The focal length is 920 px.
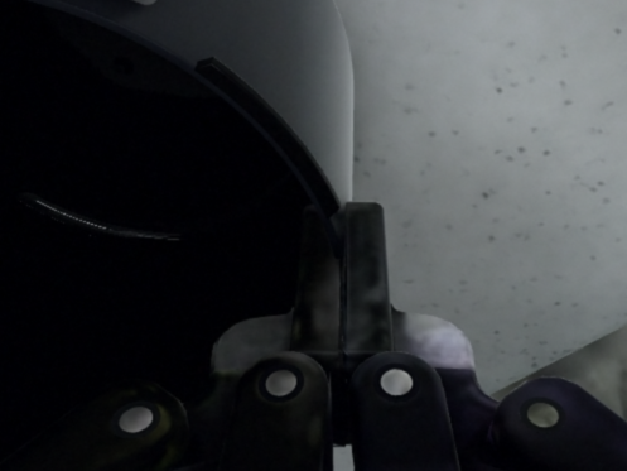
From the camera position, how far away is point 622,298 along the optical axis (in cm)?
29.2

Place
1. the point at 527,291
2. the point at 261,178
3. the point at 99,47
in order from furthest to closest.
the point at 527,291 → the point at 261,178 → the point at 99,47

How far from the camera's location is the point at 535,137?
0.26m

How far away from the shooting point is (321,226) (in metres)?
0.15

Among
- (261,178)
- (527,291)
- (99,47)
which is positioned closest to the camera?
(99,47)

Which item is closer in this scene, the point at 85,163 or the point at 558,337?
the point at 85,163

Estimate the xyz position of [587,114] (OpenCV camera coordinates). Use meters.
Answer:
(0.076, -0.034, 0.250)

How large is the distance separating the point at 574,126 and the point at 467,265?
0.196 ft

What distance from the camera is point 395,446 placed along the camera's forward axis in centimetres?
11.2

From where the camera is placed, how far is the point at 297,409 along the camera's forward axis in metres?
0.12

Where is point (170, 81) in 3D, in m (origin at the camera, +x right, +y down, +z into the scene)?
(-0.033, -0.036, 0.213)

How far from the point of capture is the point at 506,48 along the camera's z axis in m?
0.24

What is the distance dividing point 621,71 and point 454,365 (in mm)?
142

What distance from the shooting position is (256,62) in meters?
0.14

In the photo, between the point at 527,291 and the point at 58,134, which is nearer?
the point at 58,134

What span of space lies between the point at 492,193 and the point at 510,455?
165 mm

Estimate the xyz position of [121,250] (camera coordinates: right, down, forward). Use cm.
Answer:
(-5.0, 0.4, 24.2)

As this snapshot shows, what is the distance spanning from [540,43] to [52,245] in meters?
0.14

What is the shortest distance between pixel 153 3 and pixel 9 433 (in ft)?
0.36

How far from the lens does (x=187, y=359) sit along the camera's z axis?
21.1 cm

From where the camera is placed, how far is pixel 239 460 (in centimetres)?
11.1

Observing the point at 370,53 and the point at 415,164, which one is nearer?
the point at 370,53

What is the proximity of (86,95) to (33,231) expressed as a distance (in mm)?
41
